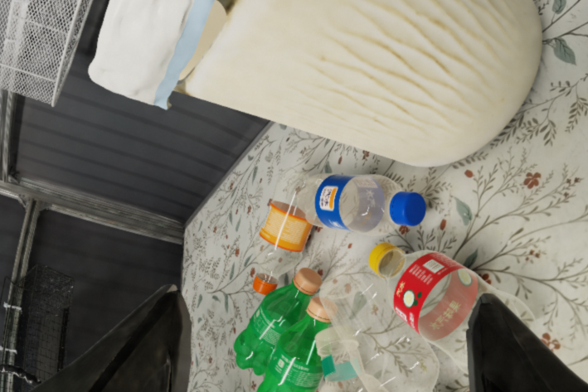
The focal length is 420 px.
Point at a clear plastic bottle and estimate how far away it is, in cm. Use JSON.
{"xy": [284, 219], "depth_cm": 48.3}
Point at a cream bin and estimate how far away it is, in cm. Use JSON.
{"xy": [400, 29], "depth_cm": 23.6}
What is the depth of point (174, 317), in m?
0.09
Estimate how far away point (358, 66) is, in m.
0.25
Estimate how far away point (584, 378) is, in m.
0.23
